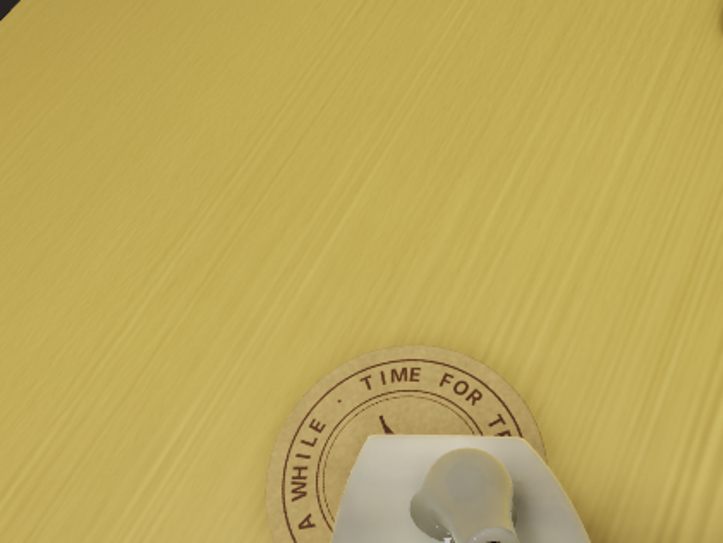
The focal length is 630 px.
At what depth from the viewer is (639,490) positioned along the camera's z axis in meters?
0.182

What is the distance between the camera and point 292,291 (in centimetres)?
26.5

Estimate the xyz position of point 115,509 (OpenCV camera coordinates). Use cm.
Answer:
(-8.6, 8.8, 23.0)

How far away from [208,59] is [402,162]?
0.451 ft

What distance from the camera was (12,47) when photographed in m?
0.420

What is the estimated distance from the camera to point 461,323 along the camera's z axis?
0.235m

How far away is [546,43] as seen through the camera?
30.8cm

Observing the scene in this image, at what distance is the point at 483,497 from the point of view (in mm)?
106

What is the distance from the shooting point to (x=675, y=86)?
272 mm

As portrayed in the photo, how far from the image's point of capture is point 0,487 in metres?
0.249

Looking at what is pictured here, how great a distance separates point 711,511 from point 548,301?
9.2 centimetres

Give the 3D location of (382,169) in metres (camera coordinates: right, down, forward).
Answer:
(0.013, -0.042, 0.290)

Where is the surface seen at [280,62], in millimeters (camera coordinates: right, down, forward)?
(-36, -101, 350)

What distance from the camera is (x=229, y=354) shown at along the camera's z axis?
25.6 cm
